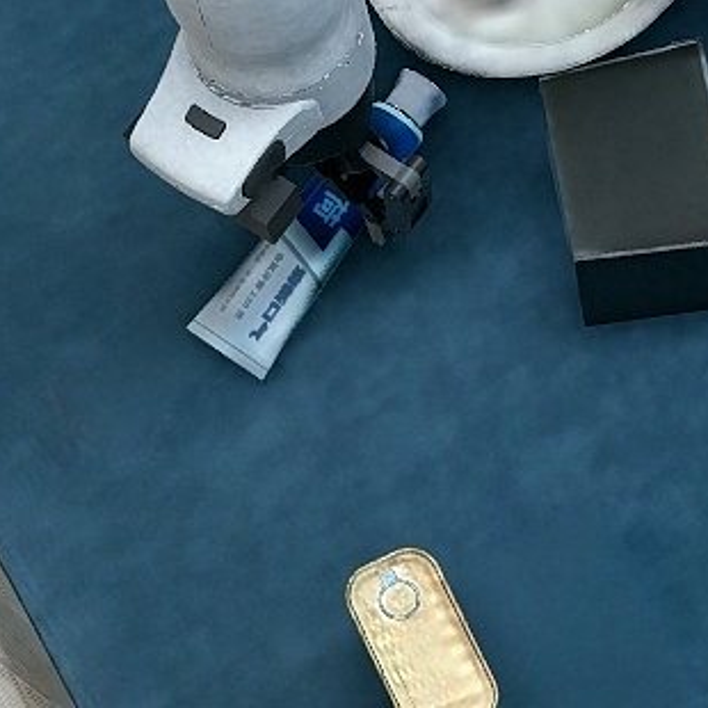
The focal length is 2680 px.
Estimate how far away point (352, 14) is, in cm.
125.5
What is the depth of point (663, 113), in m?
1.38
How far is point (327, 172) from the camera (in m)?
1.38
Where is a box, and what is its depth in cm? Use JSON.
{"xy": [654, 222], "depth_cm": 135.3}
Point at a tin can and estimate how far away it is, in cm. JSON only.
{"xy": [407, 656], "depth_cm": 130.7}
